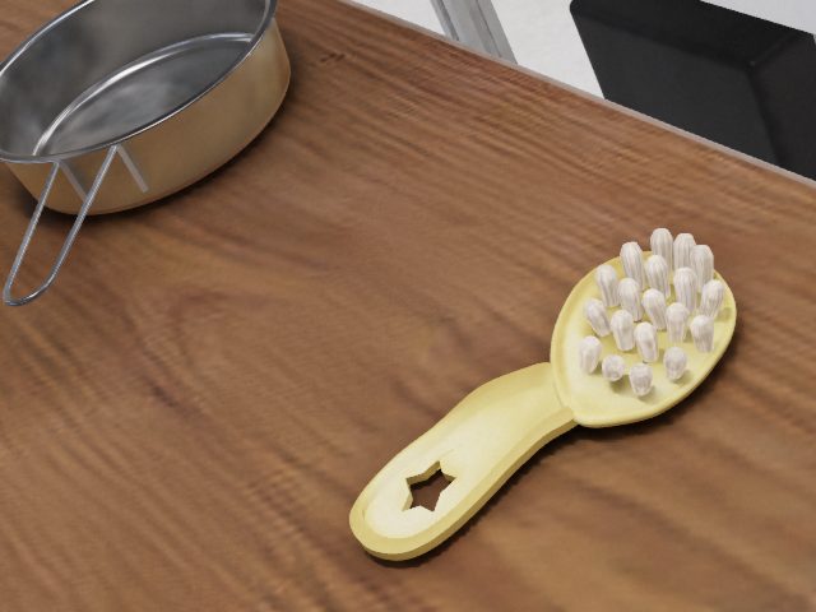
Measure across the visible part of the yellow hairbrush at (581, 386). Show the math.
Physical span ≈ 10.0 cm
Edges: (399, 560), (712, 264)
Span in the image = √((712 - 399)² + (560 - 264)²) = 431 px
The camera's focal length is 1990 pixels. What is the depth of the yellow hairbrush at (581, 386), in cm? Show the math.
Depth = focal length × physical span / span in the image = 1990 × 10.0 / 431 = 46.2 cm
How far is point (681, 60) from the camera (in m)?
0.874
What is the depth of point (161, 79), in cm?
65.6
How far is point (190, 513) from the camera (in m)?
0.481
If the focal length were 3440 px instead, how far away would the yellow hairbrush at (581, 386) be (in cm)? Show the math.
Depth = focal length × physical span / span in the image = 3440 × 10.0 / 431 = 79.8 cm
